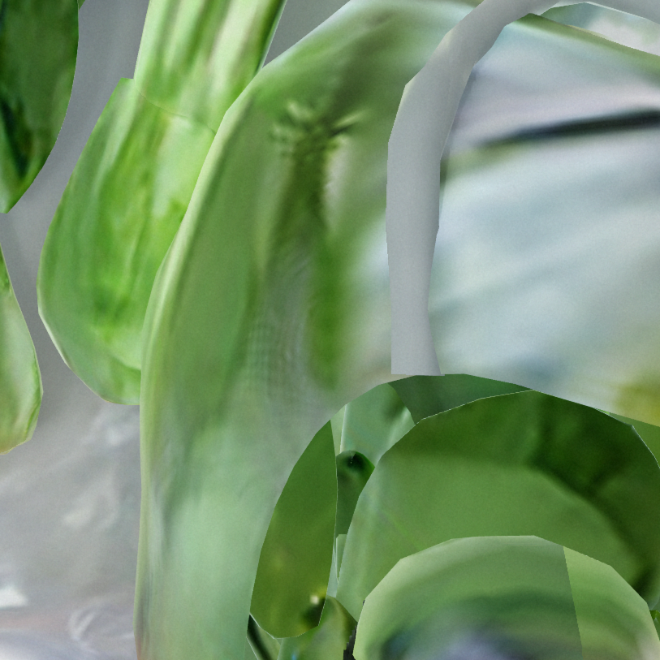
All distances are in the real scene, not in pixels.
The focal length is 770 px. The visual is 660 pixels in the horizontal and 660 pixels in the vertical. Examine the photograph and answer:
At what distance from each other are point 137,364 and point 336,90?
15.7cm

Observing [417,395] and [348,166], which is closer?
[348,166]

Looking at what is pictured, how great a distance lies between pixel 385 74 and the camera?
0.098 metres

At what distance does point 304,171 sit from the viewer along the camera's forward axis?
9.6 centimetres

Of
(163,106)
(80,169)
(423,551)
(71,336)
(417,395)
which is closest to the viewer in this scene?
(423,551)

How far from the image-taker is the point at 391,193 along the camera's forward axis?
7.6cm

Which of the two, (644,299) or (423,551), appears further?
(423,551)

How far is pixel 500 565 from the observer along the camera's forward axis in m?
0.070

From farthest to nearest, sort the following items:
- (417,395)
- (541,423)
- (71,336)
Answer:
(71,336) > (417,395) > (541,423)

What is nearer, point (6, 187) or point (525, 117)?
point (525, 117)

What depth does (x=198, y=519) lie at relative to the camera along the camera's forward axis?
0.113 m

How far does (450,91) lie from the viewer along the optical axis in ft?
0.258

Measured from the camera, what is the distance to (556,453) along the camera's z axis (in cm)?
12.2

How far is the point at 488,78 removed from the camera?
0.083 metres

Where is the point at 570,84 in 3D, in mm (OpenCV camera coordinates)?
(24, -24, 76)

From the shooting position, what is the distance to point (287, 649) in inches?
6.72

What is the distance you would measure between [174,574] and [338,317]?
0.205 feet

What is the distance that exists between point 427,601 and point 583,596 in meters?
0.015

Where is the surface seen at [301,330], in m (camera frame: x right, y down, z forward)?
(-0.003, 0.000, 0.090)

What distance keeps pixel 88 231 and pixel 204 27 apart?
7.3 centimetres

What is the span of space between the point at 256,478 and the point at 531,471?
49 millimetres

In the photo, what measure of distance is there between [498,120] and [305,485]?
0.091 m

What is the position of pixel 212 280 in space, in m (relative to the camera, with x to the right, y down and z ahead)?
(-0.017, -0.007, 0.114)
